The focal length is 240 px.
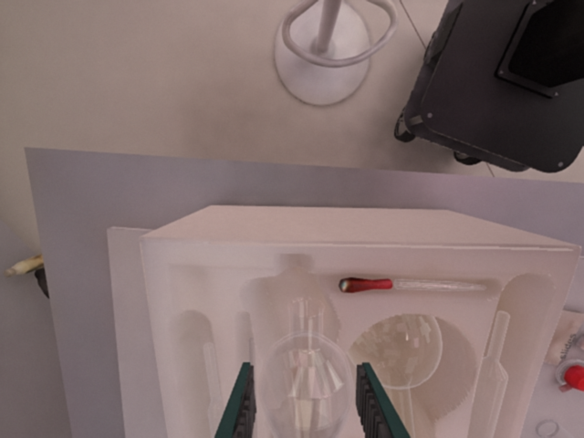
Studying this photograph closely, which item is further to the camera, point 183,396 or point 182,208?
point 182,208

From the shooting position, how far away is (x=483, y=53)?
61.9cm

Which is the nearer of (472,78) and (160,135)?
(472,78)

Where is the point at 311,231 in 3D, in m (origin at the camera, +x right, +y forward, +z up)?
(0.016, 0.201, -0.010)

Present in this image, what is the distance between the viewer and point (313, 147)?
1.039 metres

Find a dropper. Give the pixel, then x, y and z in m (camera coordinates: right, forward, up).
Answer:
(453, 285), at (0.121, 0.182, -0.049)

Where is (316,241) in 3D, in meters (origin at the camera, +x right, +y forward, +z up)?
(0.017, 0.174, -0.016)

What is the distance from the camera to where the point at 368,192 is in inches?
13.09

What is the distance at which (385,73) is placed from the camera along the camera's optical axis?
0.978 m

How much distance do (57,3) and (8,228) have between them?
0.971m

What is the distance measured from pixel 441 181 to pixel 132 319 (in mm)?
482

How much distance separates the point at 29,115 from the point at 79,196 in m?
1.122

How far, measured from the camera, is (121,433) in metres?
0.422

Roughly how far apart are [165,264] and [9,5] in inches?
59.07

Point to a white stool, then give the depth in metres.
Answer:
(313,71), 0.946 metres

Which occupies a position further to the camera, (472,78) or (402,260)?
(472,78)

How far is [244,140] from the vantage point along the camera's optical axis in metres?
1.033

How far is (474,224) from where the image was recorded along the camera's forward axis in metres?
0.236

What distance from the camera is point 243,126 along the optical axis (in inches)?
40.20
